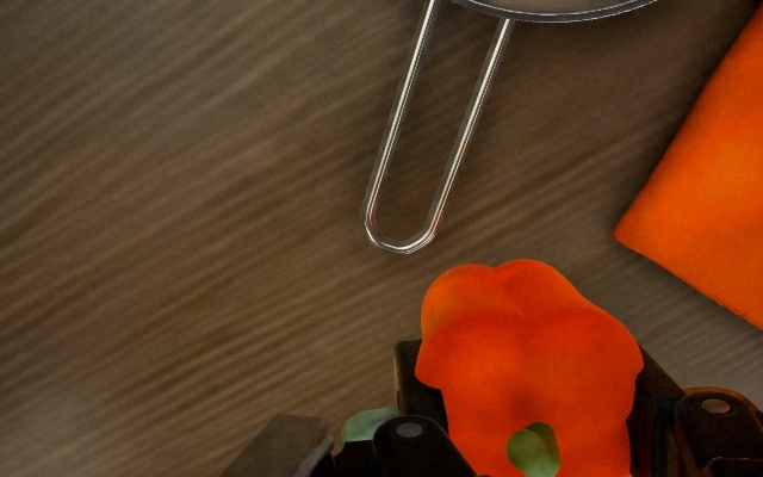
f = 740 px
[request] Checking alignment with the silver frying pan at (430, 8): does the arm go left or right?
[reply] left
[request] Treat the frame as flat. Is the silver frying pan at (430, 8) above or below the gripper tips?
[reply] above
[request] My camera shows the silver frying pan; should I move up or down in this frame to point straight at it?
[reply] up
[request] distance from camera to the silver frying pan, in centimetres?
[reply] 19.0 centimetres
